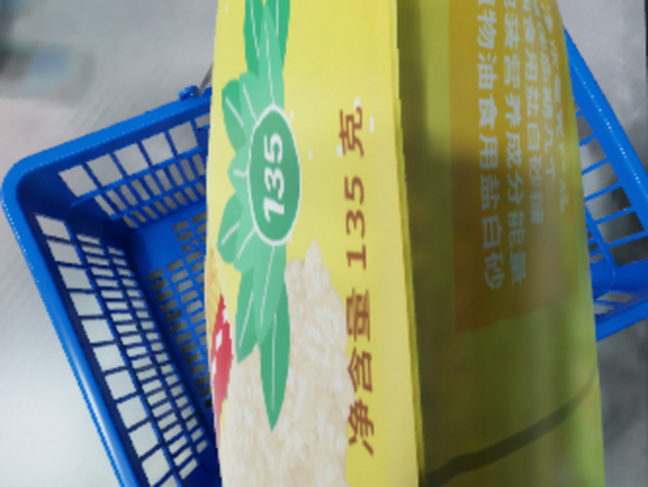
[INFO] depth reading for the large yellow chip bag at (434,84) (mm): 106
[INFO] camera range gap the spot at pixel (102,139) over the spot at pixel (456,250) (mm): 476
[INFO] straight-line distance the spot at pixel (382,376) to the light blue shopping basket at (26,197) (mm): 533
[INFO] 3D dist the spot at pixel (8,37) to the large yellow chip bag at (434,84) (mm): 755
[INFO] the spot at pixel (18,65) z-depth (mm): 780
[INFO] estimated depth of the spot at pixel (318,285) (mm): 115
